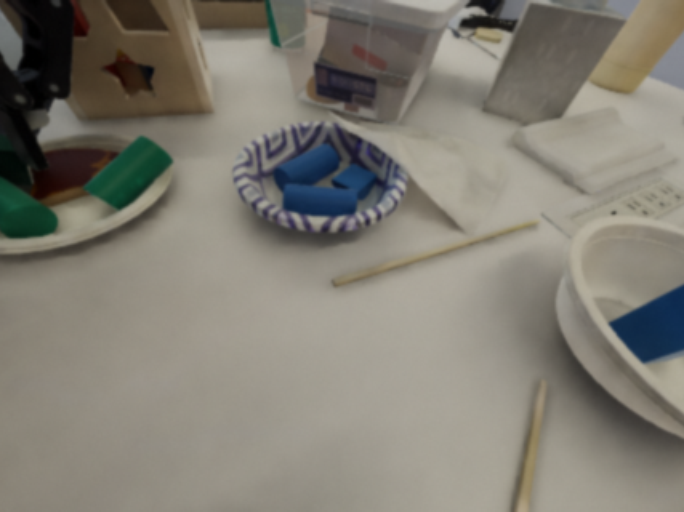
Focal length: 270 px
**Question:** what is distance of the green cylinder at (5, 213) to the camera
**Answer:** 19.4cm

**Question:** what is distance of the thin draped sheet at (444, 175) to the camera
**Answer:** 25.7cm

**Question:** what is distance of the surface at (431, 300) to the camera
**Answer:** 20.4cm

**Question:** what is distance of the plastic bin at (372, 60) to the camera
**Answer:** 30.6cm

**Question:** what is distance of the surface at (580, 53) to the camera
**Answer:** 32.4cm

